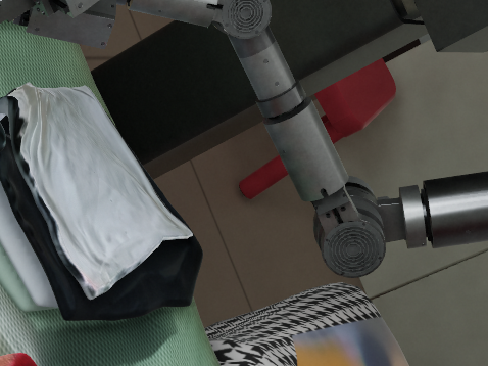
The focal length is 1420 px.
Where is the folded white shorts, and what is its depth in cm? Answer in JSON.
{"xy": [126, 221], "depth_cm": 154.6}
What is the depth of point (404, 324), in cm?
306.4
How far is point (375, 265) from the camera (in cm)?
164.5
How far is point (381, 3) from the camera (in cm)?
179.5
